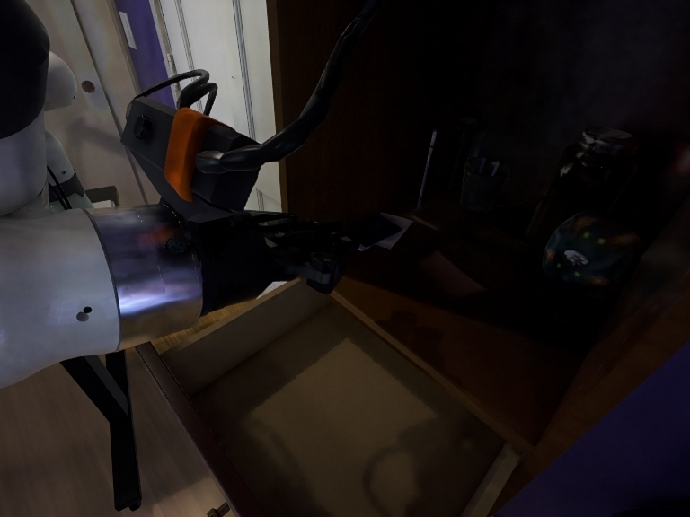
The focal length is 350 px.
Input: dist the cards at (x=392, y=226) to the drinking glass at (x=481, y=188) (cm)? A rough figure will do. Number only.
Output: 16
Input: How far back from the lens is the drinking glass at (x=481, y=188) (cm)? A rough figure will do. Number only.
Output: 56
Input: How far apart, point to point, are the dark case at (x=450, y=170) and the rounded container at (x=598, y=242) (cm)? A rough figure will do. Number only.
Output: 29
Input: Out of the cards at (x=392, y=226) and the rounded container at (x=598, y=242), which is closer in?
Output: rounded container
